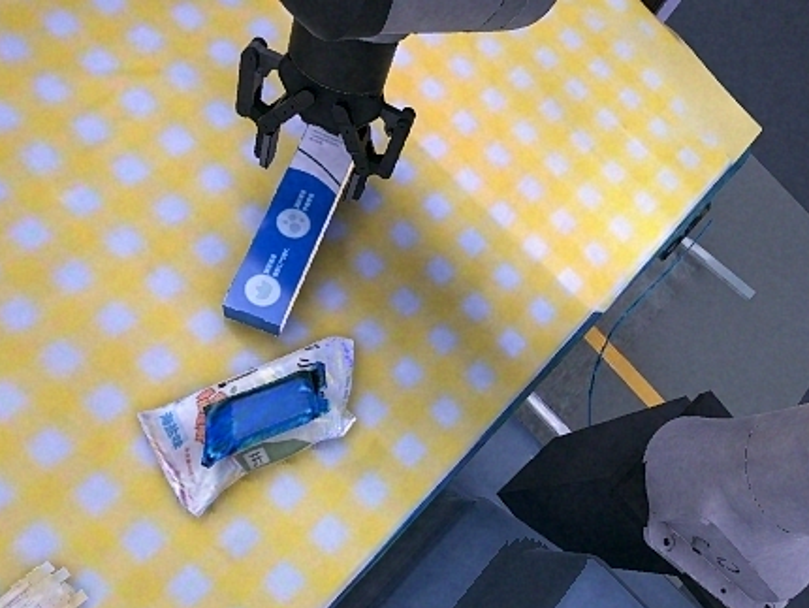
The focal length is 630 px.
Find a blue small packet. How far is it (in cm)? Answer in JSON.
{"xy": [254, 411], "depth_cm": 52.1}
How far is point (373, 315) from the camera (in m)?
0.638
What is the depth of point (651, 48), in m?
0.864
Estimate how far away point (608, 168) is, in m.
0.783
